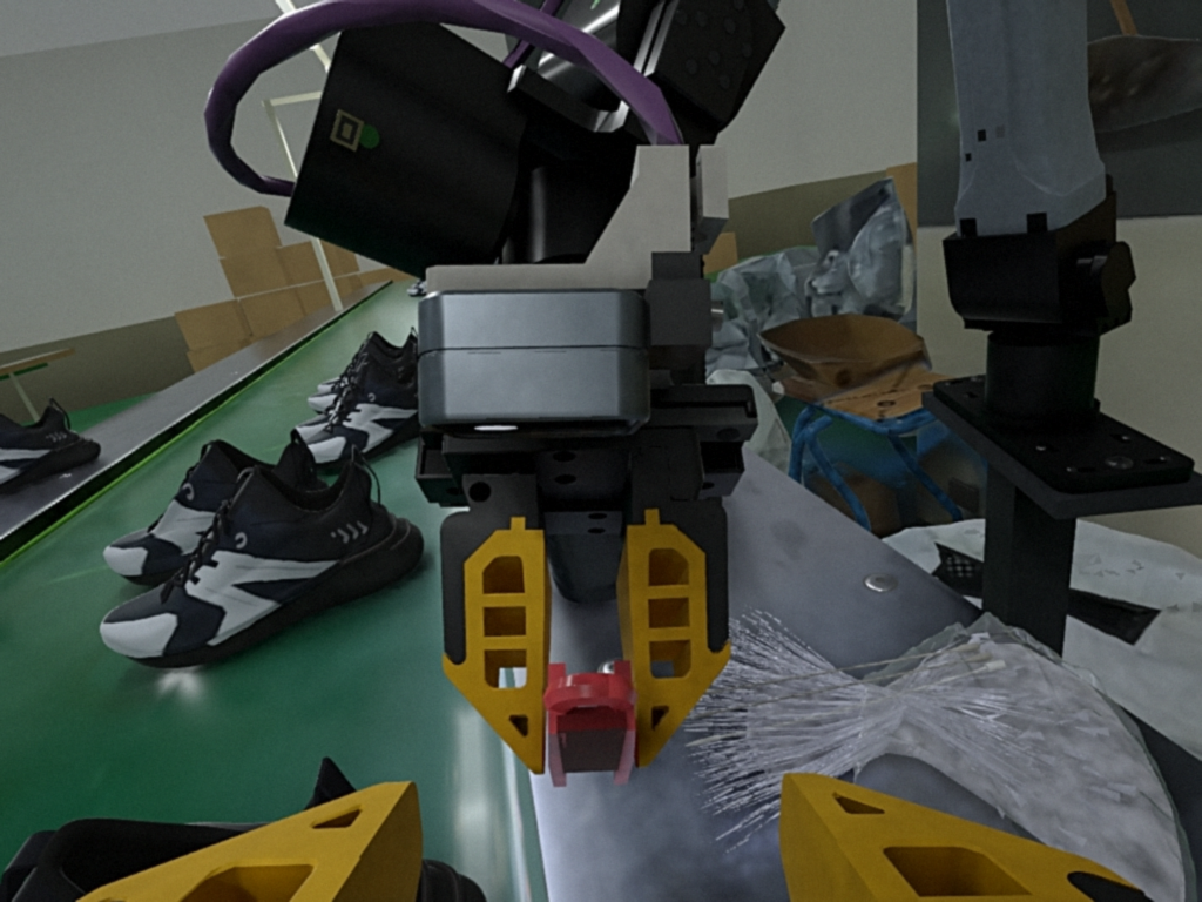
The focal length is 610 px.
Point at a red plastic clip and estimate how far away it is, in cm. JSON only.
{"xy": [573, 744], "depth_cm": 13.0}
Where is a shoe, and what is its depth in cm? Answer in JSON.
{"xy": [29, 456], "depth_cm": 90.9}
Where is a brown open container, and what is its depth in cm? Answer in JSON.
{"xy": [872, 354], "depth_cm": 140.3}
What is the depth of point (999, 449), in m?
0.416
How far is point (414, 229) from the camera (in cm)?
18.8
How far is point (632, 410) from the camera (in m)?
0.105
